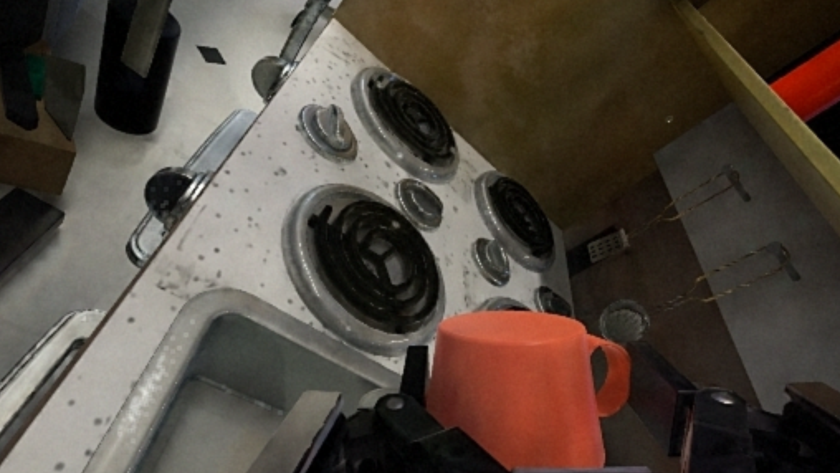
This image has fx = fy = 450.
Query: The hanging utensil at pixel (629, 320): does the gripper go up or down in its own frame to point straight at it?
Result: Down.
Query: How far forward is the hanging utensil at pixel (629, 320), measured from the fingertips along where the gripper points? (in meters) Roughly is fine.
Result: ~0.22 m.
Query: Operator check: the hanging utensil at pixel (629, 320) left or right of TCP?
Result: Right.
